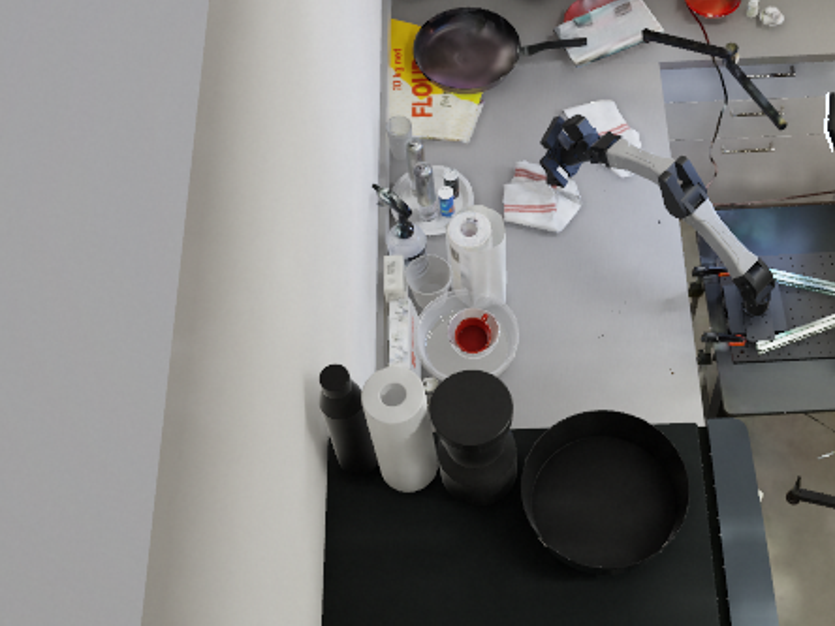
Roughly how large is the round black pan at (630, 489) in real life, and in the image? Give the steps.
Actual size ≈ 27.4 cm
Edges: (545, 431), (662, 548)
Size in pixels = √((662 − 545)² + (548 − 431)²) = 165 px
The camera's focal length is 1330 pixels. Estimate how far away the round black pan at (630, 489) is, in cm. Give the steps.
Depth = focal length × actual size / size in pixels = 1330 × 27.4 / 165 = 220.9 cm
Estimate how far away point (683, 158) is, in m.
3.19
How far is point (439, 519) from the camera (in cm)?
226.3
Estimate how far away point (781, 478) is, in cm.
414.9
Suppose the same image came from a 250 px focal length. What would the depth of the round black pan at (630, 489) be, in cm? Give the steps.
Depth = focal length × actual size / size in pixels = 250 × 27.4 / 165 = 41.5 cm
